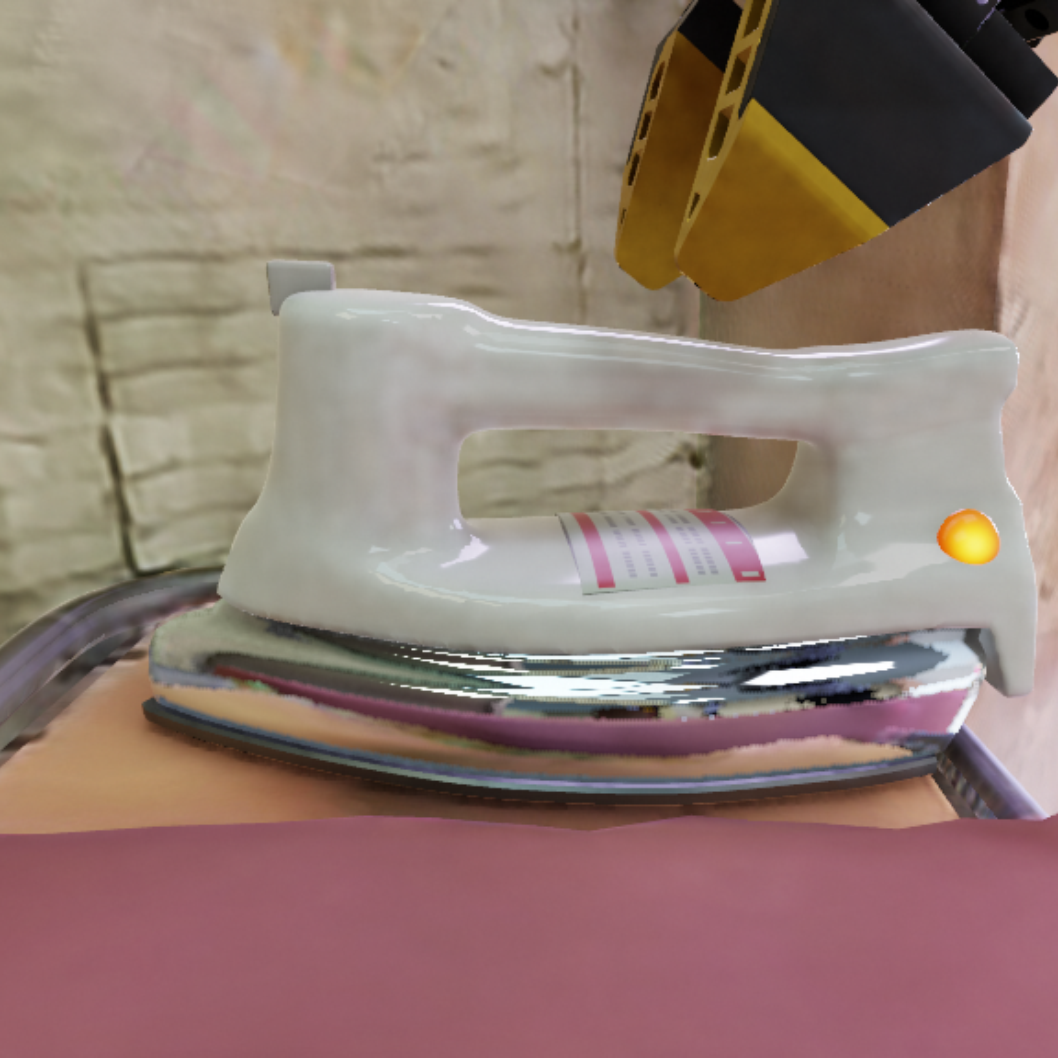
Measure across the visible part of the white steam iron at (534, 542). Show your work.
Actual span ≈ 20.7 cm
Edges: (248, 513), (1037, 595)
Span in pixels = √((1037 - 248)² + (595 - 513)²) = 793 px
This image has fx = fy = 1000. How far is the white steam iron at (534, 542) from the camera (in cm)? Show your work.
Depth = focal length × actual span / span in pixels = 1000 × 20.7 / 793 = 26.1 cm
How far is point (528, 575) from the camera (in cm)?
25.0
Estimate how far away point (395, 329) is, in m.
0.233
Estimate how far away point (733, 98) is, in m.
0.191
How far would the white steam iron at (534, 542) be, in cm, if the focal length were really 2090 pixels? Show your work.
Depth = focal length × actual span / span in pixels = 2090 × 20.7 / 793 = 54.6 cm
